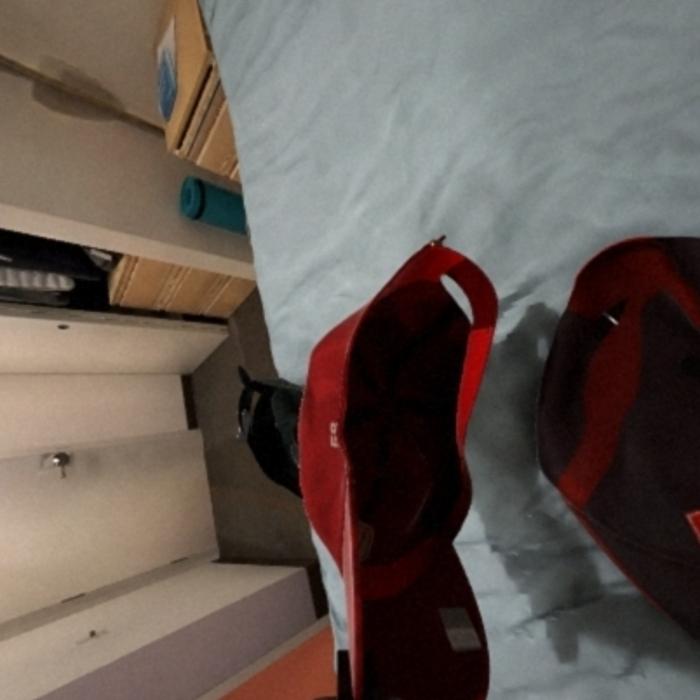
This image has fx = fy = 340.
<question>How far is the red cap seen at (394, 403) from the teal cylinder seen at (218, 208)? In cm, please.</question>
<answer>Best guess: 165.4 centimetres.</answer>
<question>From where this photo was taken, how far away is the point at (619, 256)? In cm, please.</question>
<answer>Looks like 25.9 centimetres.</answer>
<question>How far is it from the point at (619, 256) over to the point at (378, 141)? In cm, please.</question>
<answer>~34.3 centimetres</answer>
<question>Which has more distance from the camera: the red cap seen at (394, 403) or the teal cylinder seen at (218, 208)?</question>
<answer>The teal cylinder sits farther back.</answer>
